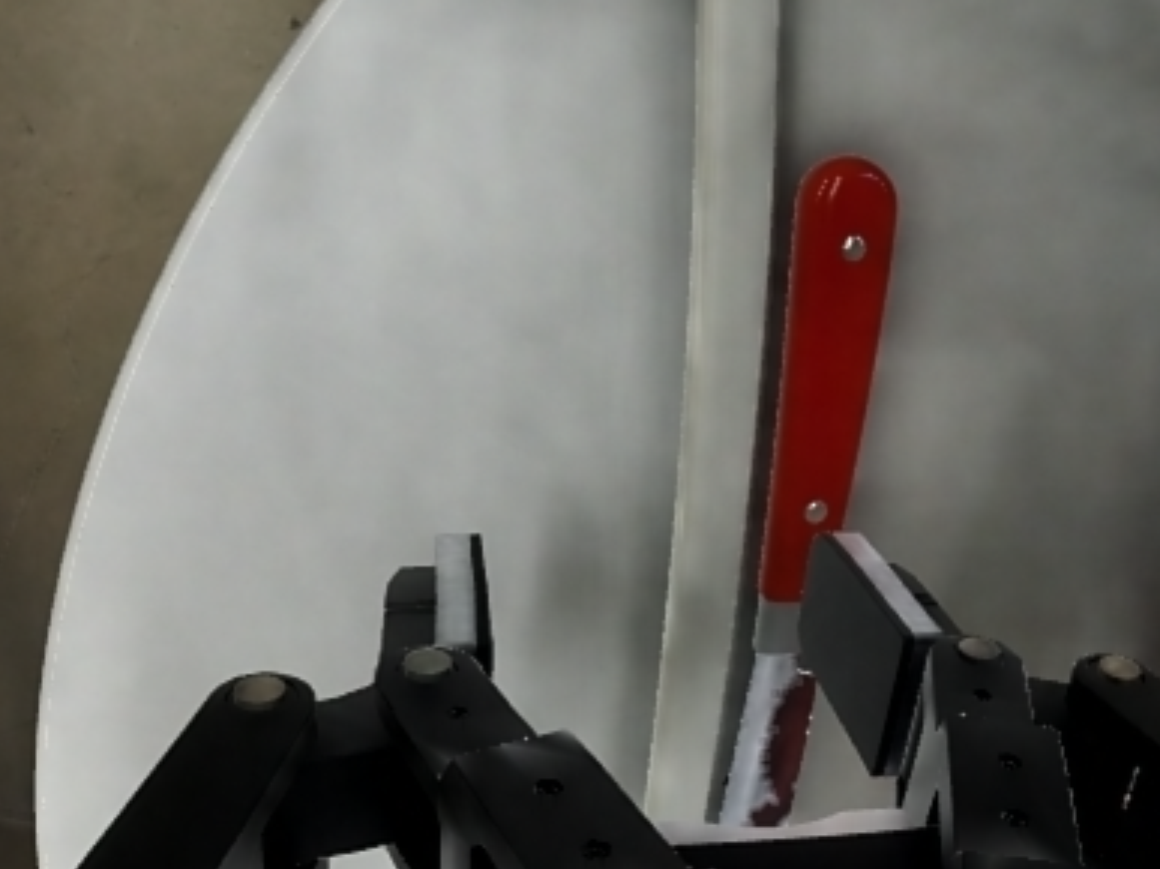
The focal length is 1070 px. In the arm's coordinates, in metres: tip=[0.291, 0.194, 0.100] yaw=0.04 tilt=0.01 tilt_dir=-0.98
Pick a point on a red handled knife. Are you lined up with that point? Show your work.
Red handled knife: at (765, 759)
Where the gripper would land: (603, 479)
Offset right in the image ≈ 0.040 m
Offset up in the image ≈ -0.063 m
Image right, in the arm's axes = (cos(yaw), sin(yaw)) = (cos(0.04), sin(0.04)) = (0.999, 0.040)
Image up, in the arm's axes = (-sin(yaw), cos(yaw)) = (-0.040, 0.999)
Move = offset right × image right + offset up × image up = 0.040 × (0.999, 0.040) + (-0.063) × (-0.040, 0.999) = (0.042, -0.061) m
Target = tip + move = (0.291, 0.194) + (0.042, -0.061) = (0.333, 0.133) m
Length of the move = √(0.042² + (-0.061)²) = 0.074 m
Lined up (within 0.02 m)? 0.074 ≥ 0.02, so no
